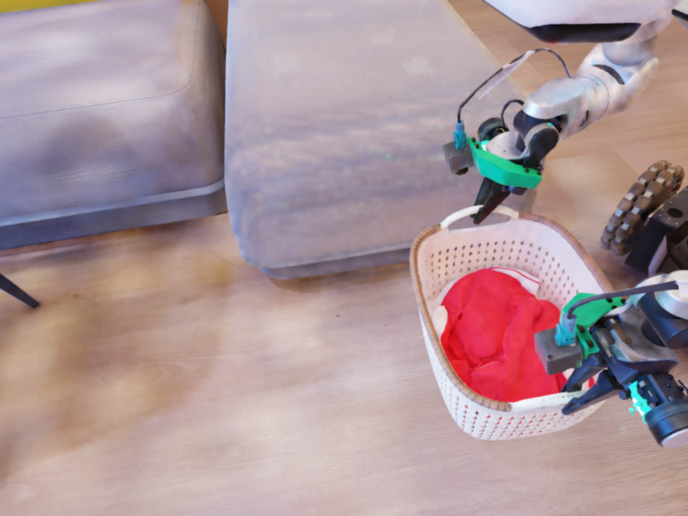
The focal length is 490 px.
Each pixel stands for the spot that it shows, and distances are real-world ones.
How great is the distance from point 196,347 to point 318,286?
10.59 inches

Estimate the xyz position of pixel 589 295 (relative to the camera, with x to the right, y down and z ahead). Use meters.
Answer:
(0.231, 0.035, 0.459)

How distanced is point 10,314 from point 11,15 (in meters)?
0.776

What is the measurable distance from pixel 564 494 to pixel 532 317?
275 mm

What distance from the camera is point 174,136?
3.233 feet

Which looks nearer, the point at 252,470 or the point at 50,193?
the point at 252,470

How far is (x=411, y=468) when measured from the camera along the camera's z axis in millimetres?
754

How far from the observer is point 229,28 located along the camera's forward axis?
1.153 metres

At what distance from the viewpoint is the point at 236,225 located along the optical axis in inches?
33.76

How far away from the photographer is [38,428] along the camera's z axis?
84.0cm

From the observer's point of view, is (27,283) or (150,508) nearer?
(150,508)

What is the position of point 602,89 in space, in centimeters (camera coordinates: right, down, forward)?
(33.3, -21.7, 62.9)

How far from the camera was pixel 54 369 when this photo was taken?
3.021 feet

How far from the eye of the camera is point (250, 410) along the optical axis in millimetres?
837

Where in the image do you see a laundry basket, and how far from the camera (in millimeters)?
[586,269], 640 millimeters

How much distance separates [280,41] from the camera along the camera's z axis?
1.029 metres

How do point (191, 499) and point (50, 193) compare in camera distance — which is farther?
point (50, 193)

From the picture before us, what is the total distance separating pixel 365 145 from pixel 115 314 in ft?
2.040
